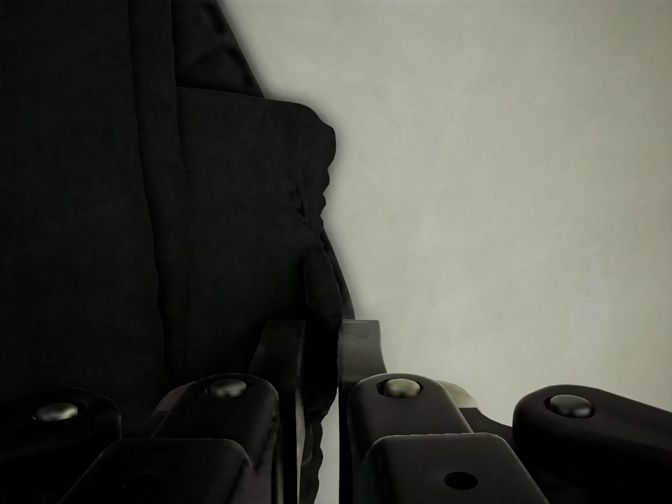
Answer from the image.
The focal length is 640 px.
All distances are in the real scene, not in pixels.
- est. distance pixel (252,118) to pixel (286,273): 1 in.
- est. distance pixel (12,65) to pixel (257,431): 3 in.
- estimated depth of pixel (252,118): 5 in.
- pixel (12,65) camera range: 4 in.
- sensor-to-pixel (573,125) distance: 7 in.
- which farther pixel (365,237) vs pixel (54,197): Pixel (365,237).
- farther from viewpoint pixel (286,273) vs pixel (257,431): Pixel (286,273).
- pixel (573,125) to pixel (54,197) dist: 5 in.
